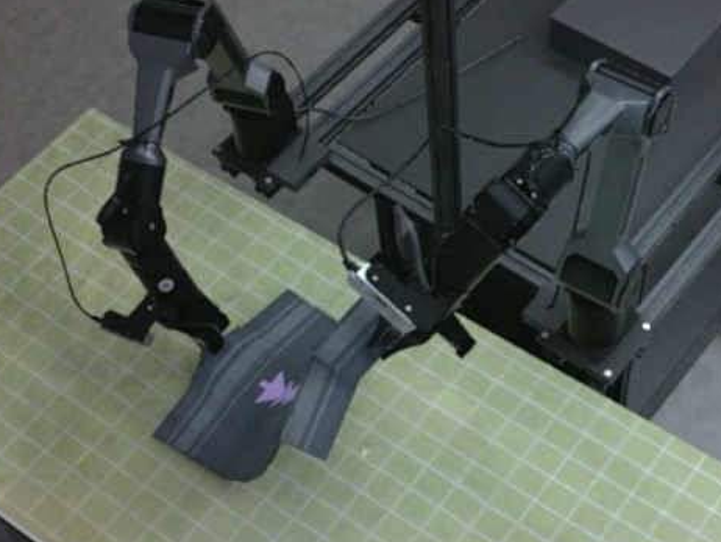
Query: Between the surface at (14, 328) and the surface at (186, 502), how far is it? No need to be exact. Answer in a sentence.
Result: My estimate is 0.4 metres.
Query: From this vantage point, how far off is the hand towel at (237, 433)? No need to be exact. Tell me briefly.
Result: Roughly 1.7 metres from the viewpoint.
Query: Tell me: the surface at (356, 528) or the surface at (0, 160), which is nearer the camera? Tell me briefly.
Result: The surface at (356, 528), I think.
Query: which is deeper the surface at (186, 502) or the surface at (71, 221)
Tell me briefly.
Result: Probably the surface at (71, 221).
